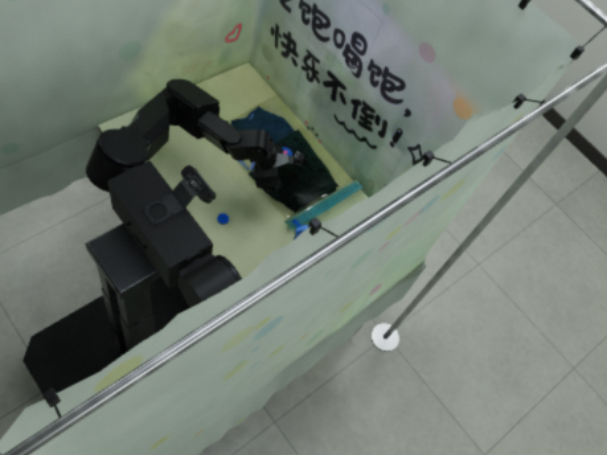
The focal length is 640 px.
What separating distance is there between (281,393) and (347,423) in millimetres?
284

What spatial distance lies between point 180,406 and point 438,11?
1.067m

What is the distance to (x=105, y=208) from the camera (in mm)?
2774

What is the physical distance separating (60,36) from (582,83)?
1.289 metres

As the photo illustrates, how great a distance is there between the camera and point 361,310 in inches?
76.45

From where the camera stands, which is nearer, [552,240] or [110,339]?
[110,339]

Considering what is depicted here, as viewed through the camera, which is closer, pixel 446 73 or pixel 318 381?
pixel 446 73

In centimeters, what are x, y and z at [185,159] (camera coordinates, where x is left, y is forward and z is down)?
(38.7, 209.0, -22.4)

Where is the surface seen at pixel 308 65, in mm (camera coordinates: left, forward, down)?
(-17, 2035, -521)

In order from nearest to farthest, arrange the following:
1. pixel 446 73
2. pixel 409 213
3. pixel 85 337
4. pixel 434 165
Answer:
pixel 434 165 < pixel 409 213 < pixel 446 73 < pixel 85 337

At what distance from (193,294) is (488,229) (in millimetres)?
2045

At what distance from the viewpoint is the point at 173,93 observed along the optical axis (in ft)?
5.753

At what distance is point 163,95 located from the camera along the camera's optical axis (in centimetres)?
175.7

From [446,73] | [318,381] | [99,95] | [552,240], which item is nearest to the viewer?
[446,73]

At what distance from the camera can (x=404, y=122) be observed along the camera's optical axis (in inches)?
71.34

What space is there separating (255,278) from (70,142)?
1.392 m

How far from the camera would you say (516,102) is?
115.5 cm

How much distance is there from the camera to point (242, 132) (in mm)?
1677

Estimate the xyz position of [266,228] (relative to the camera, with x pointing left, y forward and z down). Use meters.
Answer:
(0.118, 2.020, 0.002)

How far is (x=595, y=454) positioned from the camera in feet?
8.636

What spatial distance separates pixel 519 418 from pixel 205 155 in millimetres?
1679

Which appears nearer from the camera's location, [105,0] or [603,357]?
[105,0]

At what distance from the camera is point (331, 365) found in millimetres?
2615
